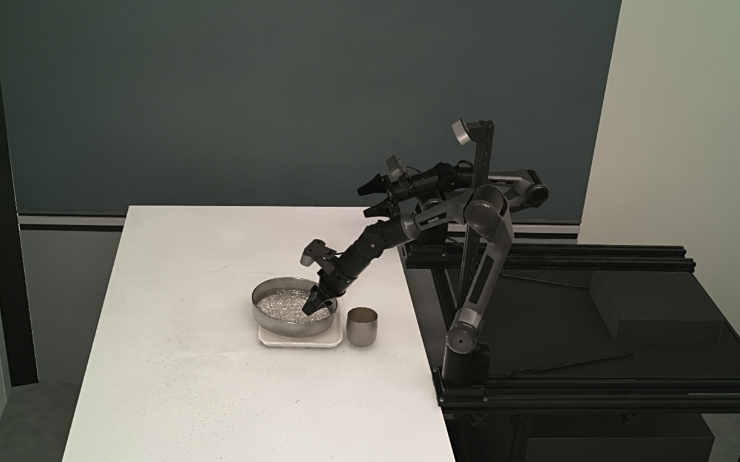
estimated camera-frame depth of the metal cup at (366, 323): 214 cm
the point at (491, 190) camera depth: 186 cm
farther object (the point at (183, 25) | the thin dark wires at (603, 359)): the point at (183, 25)
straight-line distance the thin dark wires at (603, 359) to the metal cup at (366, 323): 57 cm
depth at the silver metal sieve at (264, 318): 217 cm
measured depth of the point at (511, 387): 209 cm
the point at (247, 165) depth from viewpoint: 288 cm
